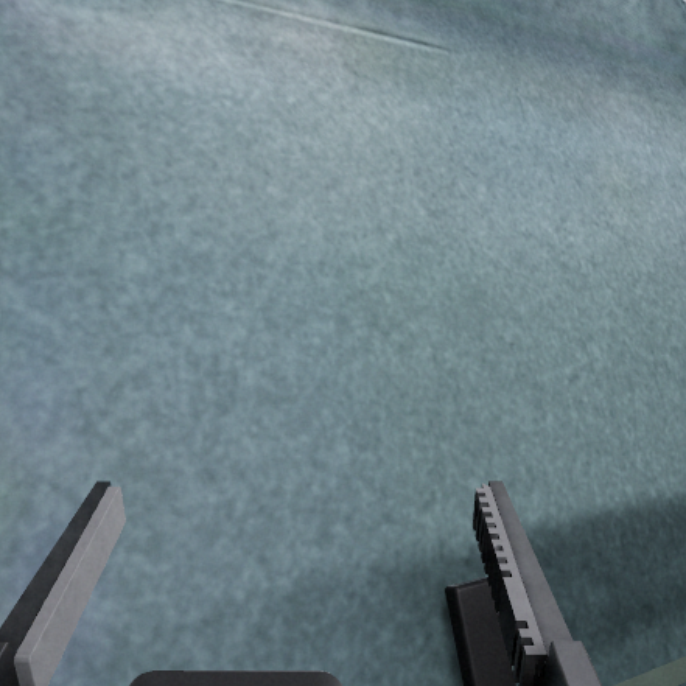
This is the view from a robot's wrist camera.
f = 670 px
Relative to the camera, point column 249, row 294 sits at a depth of eighty centimetres.
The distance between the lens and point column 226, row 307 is seventy-eight centimetres.
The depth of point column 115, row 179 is seventy-six centimetres.
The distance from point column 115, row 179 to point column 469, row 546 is sixty-one centimetres.
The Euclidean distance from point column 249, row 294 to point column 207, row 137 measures twenty-one centimetres.
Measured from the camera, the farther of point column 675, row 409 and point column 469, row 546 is point column 675, row 409.
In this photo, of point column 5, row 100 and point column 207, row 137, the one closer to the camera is point column 5, row 100.
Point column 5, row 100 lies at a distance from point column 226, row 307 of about thirty-two centimetres.
